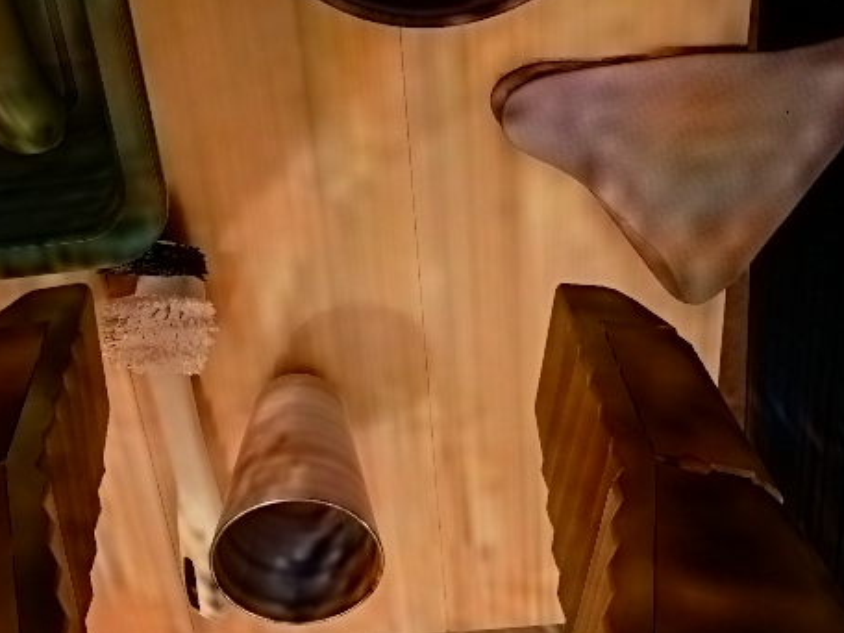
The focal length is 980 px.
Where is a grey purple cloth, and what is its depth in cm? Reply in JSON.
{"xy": [645, 147], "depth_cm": 42.9}
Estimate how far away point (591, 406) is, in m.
0.12
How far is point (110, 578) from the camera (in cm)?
56.1
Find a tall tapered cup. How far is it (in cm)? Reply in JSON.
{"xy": [285, 467], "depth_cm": 41.6}
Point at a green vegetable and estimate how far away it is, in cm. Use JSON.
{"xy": [34, 113], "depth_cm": 39.5}
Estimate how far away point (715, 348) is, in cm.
48.8
